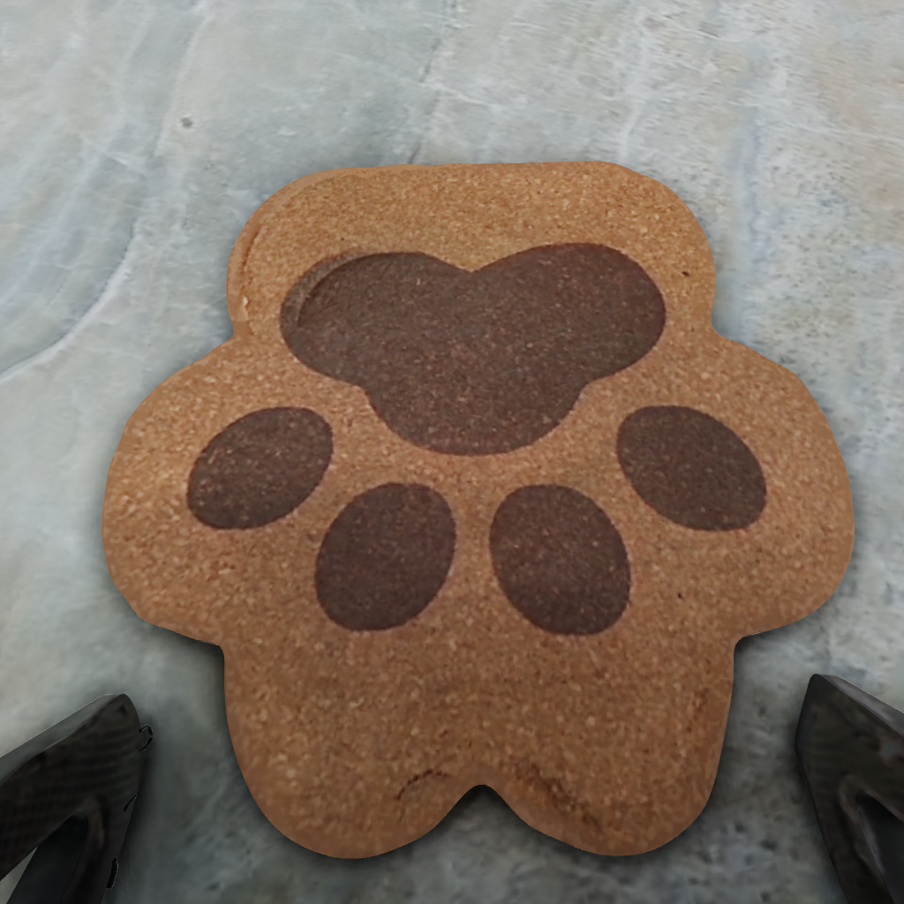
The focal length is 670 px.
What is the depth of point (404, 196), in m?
0.131
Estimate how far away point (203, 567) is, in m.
0.103
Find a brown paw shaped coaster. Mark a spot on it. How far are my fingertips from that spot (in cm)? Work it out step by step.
Where the fingertips would meet: at (462, 717), depth ≈ 9.5 cm
Brown paw shaped coaster: at (462, 583), depth ≈ 10.1 cm
Forward = object depth − fingertip depth = 10.1 − 9.5 = 0.6 cm
Right of the fingertips ≈ 0.0 cm
Down from the fingertips ≈ -1.8 cm
Total distance = √(forward² + right² + down²) = √(0.6² + 0.0² + (-1.8)²) = 1.9 cm
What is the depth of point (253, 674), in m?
0.096
